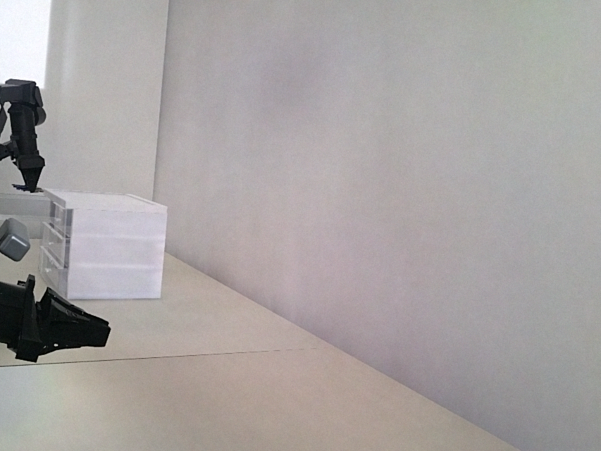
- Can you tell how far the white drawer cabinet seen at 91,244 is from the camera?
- 1.55 meters, roughly.
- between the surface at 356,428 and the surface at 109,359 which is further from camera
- The surface at 109,359 is further away.
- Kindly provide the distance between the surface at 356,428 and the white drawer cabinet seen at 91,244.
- I get 0.86 meters.
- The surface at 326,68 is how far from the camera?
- Maybe 1.46 meters.
